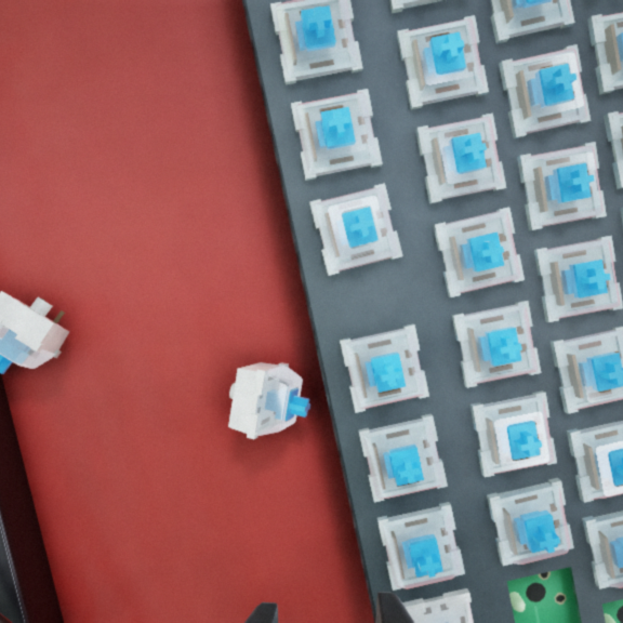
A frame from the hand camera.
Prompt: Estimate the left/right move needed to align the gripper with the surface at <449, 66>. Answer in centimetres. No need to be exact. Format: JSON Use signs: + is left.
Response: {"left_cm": -2}

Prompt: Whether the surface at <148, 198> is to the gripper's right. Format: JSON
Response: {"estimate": false}

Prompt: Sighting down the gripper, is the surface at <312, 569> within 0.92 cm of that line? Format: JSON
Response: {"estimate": false}

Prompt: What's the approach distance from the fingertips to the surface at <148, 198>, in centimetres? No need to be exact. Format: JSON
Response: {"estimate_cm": 6}

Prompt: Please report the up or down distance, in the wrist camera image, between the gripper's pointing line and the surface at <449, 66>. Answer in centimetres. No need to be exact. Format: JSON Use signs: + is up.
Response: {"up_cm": 9}

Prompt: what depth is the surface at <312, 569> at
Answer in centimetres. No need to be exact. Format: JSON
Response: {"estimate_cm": 15}

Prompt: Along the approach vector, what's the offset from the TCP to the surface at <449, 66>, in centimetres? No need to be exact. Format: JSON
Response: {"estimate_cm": 4}

